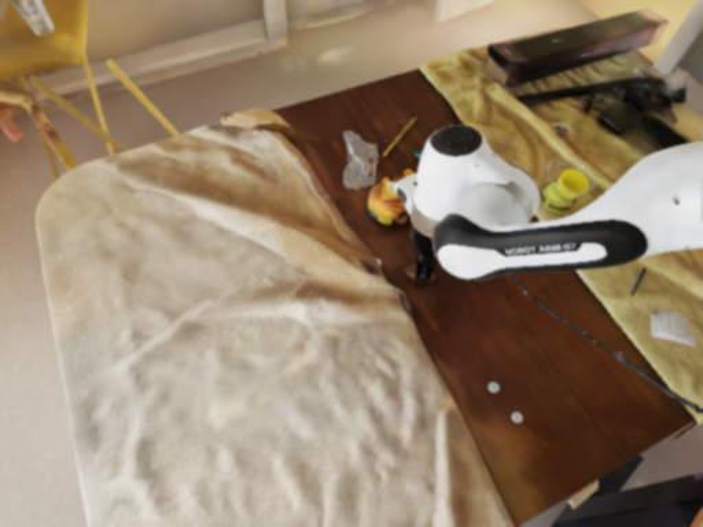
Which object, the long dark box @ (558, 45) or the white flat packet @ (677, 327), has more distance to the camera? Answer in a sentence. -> The long dark box is further away.
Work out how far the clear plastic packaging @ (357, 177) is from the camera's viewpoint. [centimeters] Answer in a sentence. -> I'd estimate 106.9 centimeters.
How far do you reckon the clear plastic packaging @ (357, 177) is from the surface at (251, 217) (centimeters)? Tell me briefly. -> Approximately 24.7 centimeters.
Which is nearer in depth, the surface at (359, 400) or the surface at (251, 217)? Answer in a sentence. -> Pretty sure it's the surface at (359, 400).
